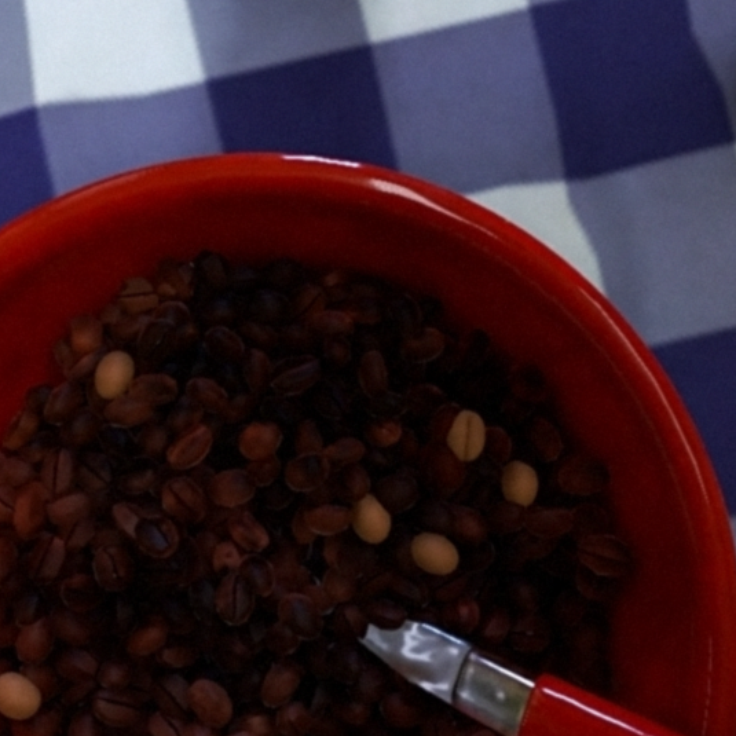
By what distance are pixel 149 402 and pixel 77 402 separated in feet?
0.054

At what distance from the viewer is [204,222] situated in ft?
0.504

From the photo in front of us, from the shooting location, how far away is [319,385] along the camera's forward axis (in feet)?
0.560

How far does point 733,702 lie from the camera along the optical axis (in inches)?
5.75

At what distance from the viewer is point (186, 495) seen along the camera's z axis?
0.543 ft

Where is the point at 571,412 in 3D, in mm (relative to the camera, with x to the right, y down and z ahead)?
(40, 8, 169)

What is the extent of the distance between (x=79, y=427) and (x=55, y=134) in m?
0.078

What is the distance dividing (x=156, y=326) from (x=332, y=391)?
0.037 metres

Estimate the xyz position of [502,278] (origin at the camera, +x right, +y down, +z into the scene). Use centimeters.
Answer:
(2.4, -1.6, 15.1)

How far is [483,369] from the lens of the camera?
173 mm

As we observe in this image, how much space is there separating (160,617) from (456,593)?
59 mm

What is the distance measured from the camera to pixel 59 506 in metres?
0.169

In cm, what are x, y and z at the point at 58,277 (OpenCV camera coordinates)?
(-5.8, -1.7, 15.3)

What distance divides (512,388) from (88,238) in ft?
0.282

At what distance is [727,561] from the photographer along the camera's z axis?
0.482 ft

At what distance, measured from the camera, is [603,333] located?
5.80 inches

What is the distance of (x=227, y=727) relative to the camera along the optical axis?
17.1 cm

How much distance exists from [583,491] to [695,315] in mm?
65
